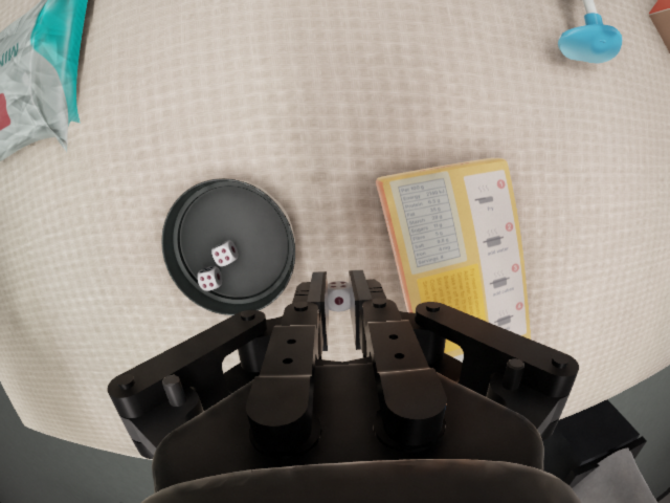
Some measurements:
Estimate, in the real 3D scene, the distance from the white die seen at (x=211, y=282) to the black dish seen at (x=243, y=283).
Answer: 0.8 inches
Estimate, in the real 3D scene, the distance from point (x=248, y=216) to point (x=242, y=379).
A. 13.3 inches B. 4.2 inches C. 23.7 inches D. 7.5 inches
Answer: B.
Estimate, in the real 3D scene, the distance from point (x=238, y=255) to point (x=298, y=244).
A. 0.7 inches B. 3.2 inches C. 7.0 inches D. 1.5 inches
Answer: D.
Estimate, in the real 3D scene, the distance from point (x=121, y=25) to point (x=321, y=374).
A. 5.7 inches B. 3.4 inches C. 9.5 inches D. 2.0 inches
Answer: C.
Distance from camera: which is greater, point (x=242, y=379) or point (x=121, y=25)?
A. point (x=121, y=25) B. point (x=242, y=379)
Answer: A.
